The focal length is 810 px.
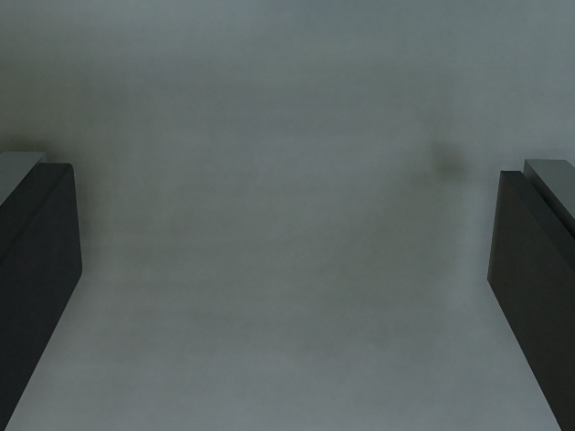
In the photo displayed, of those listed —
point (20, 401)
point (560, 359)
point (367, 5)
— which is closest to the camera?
point (560, 359)

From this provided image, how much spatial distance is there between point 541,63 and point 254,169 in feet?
0.12

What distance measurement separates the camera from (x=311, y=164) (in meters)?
0.10

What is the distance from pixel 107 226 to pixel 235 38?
2.9 centimetres

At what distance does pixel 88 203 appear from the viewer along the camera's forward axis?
0.330 ft

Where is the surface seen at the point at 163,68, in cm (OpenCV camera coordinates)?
(-1.4, -1.7, 9.4)

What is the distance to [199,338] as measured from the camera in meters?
0.11

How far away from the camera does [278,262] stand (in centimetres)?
10.4

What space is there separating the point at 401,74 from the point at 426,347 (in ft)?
0.12

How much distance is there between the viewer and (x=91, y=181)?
10.0cm

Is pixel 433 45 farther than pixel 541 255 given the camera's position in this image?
Yes

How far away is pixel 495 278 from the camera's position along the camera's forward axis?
0.08 m

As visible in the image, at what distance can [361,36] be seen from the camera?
3.65 inches

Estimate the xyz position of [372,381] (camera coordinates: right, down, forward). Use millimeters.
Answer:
(12, 23, 111)

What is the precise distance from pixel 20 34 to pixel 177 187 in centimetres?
2.5

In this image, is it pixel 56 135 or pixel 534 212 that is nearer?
pixel 534 212

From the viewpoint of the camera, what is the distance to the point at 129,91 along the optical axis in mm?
95

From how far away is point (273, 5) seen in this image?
91 mm

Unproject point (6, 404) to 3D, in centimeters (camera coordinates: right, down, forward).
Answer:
(-2.1, 1.4, 6.1)

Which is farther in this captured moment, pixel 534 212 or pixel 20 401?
pixel 20 401

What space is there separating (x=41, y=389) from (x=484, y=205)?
64 mm

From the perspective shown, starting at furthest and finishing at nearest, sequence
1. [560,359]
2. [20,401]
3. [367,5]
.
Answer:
[20,401] → [367,5] → [560,359]
